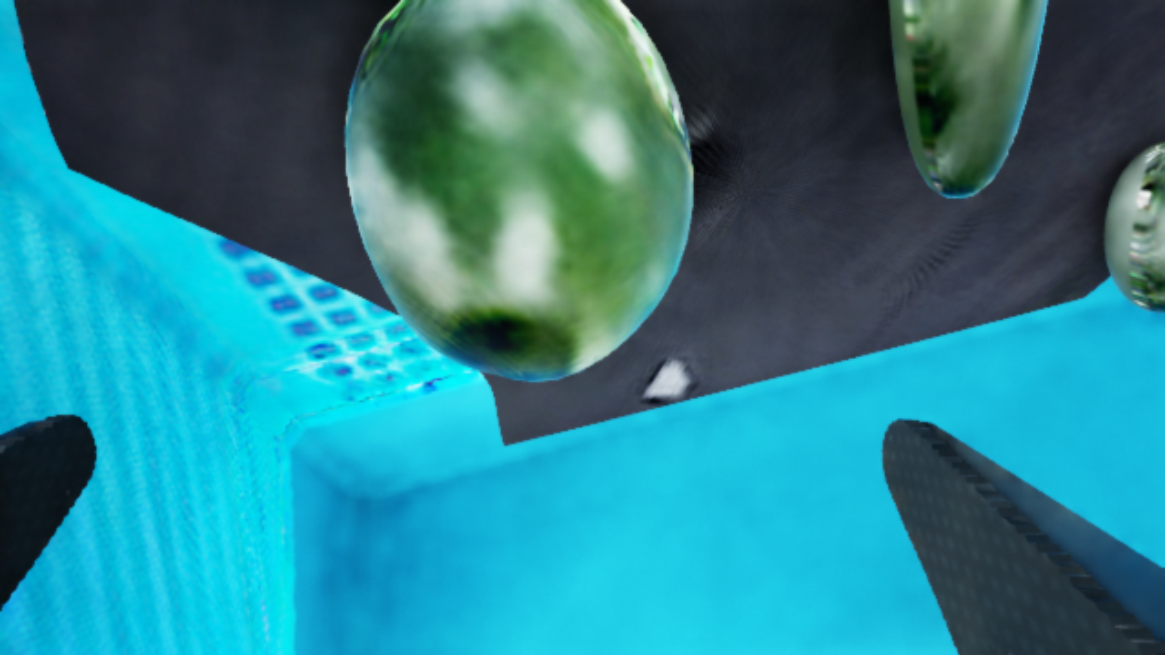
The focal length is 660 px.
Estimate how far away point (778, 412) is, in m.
0.23
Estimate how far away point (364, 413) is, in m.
0.20
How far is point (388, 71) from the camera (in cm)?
10.0
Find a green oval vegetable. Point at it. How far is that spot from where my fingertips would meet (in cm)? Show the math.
Where the fingertips would meet: at (499, 401), depth: about 7.5 cm
Green oval vegetable: at (470, 104), depth: about 9.3 cm
Forward = object depth - fingertip depth = 9.3 - 7.5 = 1.8 cm
Right of the fingertips: about -0.6 cm
Down from the fingertips: about -4.0 cm
Total distance = sqrt(forward^2 + right^2 + down^2) = sqrt(1.8^2 + (-0.6)^2 + (-4.0)^2) = 4.4 cm
